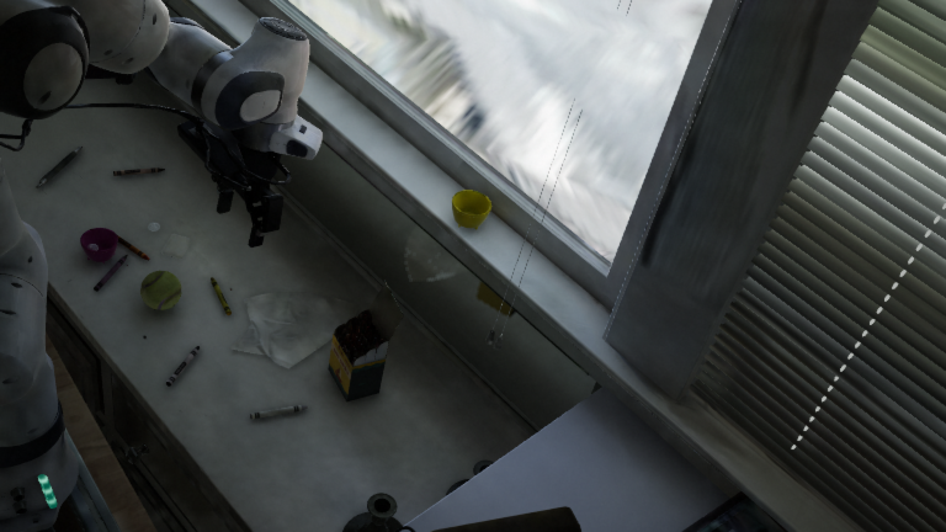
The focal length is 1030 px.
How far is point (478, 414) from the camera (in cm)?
166.5
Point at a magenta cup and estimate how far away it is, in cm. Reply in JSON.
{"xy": [109, 244], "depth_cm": 176.9}
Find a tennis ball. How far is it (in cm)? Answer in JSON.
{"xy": [157, 291], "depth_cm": 165.3}
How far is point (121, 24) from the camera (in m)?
1.098
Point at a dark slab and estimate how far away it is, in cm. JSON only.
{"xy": [759, 512], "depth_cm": 129.1}
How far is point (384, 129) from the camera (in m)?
1.693
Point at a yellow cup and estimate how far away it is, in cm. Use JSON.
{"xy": [464, 211], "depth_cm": 157.1}
